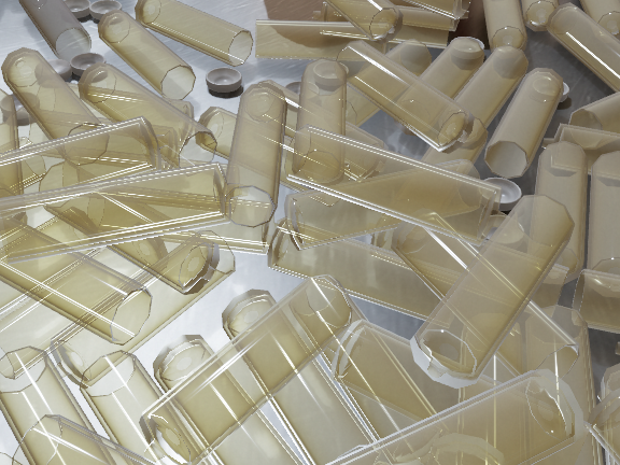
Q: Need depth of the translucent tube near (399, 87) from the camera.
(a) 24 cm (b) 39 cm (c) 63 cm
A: a
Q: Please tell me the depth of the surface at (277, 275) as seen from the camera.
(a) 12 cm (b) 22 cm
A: b
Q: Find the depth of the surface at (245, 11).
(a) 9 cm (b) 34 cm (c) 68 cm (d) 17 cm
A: b
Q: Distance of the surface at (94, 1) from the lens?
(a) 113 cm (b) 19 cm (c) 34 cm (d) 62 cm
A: c
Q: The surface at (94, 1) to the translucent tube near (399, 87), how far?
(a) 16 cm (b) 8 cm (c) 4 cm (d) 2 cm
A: a
